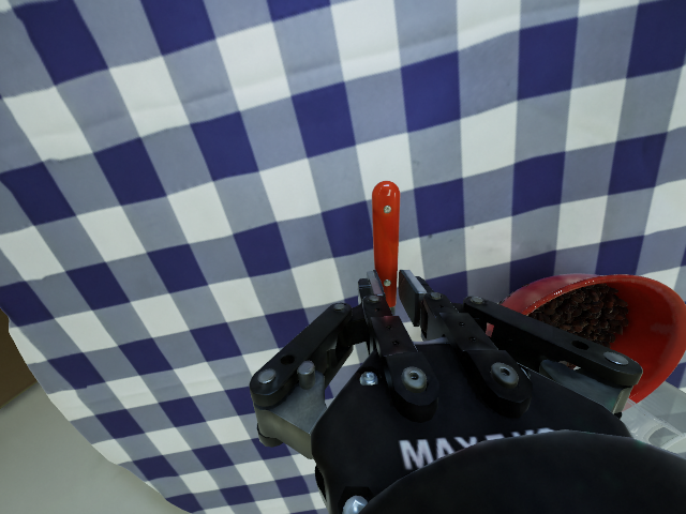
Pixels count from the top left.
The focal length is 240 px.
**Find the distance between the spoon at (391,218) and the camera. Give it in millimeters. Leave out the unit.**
151

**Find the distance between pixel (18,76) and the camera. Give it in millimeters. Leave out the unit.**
172

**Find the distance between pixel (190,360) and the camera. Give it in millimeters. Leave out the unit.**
265

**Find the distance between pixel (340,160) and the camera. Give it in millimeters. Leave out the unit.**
196

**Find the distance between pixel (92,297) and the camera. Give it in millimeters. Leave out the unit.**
235

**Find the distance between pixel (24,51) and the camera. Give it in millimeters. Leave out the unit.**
168

